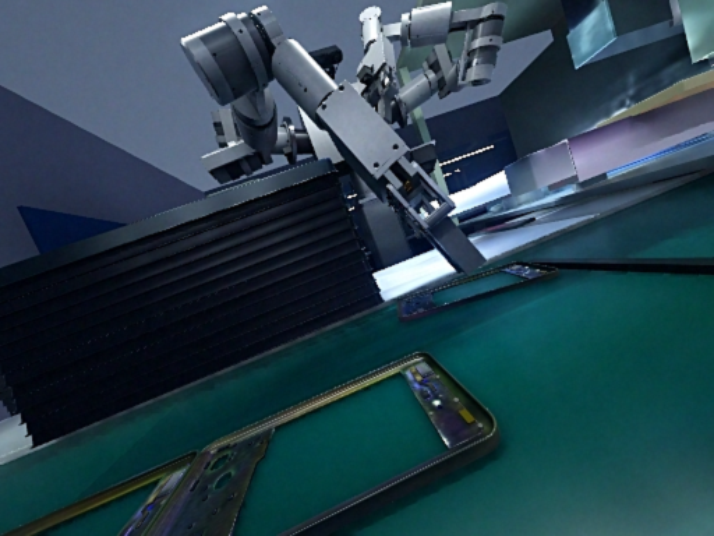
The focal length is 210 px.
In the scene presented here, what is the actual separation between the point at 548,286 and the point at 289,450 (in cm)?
25.3

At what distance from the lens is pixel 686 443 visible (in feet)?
0.230

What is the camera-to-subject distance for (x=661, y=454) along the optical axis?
0.070 m

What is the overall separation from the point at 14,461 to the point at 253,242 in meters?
0.414

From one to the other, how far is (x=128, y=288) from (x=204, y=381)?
0.519ft

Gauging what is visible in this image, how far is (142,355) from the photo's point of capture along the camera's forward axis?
0.274 m

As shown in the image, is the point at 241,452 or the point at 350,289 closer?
the point at 241,452

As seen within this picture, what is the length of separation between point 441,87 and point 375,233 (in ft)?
2.179

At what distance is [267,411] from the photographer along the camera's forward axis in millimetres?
177

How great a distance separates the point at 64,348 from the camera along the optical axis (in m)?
0.264

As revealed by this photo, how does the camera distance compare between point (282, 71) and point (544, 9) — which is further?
point (544, 9)

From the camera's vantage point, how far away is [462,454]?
8.5 cm

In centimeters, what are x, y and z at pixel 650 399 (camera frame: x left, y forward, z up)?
(-11.7, 8.5, -5.3)

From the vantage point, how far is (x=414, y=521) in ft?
0.250

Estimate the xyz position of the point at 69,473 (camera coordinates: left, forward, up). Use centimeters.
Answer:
(26.3, 19.6, -18.8)

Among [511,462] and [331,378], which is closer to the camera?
[511,462]

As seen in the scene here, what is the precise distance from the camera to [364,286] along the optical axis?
1.010 feet
